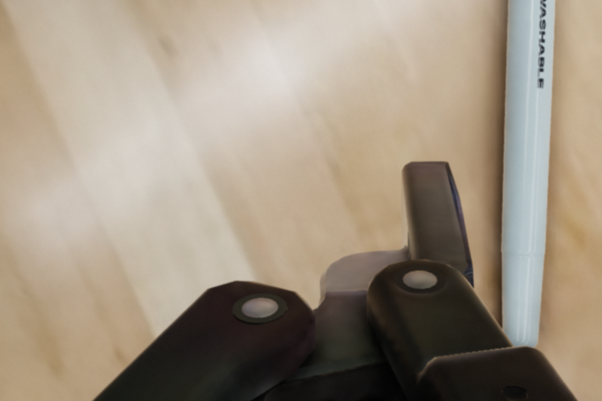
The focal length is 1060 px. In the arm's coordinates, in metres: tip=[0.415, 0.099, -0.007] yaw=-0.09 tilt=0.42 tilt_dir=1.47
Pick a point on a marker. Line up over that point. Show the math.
Marker: at (519, 132)
Where the gripper would land: (489, 207)
Gap right in the picture ≈ 0.004 m
Gap up in the picture ≈ 0.017 m
Picture right, in the arm's axes = (cos(yaw), sin(yaw)) = (cos(-0.09), sin(-0.09)) = (0.996, -0.090)
Picture up, in the arm's axes = (-sin(yaw), cos(yaw)) = (0.090, 0.996)
Move = gap right * picture right + gap up * picture up = 0.004 * (0.996, -0.090) + 0.017 * (0.090, 0.996) = (0.006, 0.017) m
Target = tip + move = (0.415, 0.099) + (0.006, 0.017) = (0.421, 0.116) m
Length of the move = sqrt(0.006^2 + 0.017^2) = 0.018 m
Lined up to begin with (within 0.02 m)? 0.018 < 0.02, so yes
